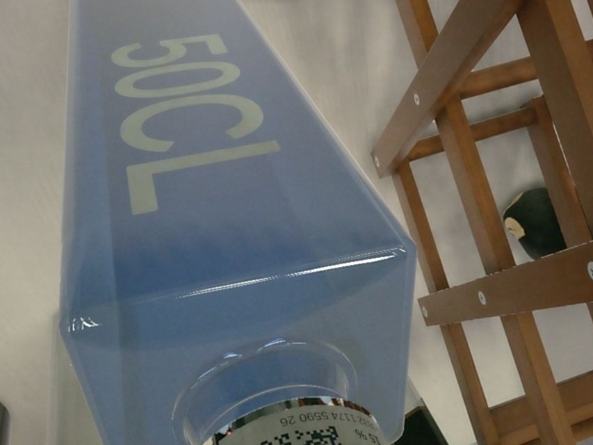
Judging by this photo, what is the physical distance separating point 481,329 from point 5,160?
415 millimetres

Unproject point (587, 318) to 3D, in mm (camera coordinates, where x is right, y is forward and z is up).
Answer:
(284, 608, -94)

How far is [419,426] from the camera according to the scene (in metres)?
0.395

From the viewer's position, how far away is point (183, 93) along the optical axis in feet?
0.506

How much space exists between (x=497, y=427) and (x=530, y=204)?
0.163m

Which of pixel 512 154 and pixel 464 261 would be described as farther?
pixel 464 261

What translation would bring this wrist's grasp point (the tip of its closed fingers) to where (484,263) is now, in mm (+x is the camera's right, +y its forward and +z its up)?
(95, 243, -2)

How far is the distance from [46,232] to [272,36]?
0.184 m

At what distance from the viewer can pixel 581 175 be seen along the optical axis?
0.693 ft

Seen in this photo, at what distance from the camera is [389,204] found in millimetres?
458

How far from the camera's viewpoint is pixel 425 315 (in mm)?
406

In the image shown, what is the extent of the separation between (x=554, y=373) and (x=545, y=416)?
15.19 inches

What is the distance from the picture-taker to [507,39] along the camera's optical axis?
0.408m

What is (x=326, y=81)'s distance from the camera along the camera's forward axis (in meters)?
0.389

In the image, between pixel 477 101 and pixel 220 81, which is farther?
pixel 477 101

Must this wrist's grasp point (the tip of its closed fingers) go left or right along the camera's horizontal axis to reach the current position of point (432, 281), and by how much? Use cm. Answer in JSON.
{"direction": "right", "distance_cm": 8.9}

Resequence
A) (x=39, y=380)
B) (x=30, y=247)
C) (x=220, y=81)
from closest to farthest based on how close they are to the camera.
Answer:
1. (x=220, y=81)
2. (x=30, y=247)
3. (x=39, y=380)

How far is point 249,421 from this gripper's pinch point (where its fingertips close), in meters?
0.025

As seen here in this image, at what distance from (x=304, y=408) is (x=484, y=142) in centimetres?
39.0

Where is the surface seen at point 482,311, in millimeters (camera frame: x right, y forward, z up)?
(92, 310, -44)

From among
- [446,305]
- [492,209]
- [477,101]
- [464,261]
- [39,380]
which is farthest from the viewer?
[464,261]

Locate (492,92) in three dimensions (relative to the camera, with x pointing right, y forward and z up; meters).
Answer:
(0.134, 0.428, 0.089)

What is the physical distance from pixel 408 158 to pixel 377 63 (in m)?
0.066

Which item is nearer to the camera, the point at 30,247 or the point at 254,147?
the point at 254,147

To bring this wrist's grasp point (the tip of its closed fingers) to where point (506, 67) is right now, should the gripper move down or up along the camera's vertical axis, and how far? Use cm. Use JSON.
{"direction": "up", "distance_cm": 9.6}

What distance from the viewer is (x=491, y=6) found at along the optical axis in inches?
8.63

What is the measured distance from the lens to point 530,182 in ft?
1.591
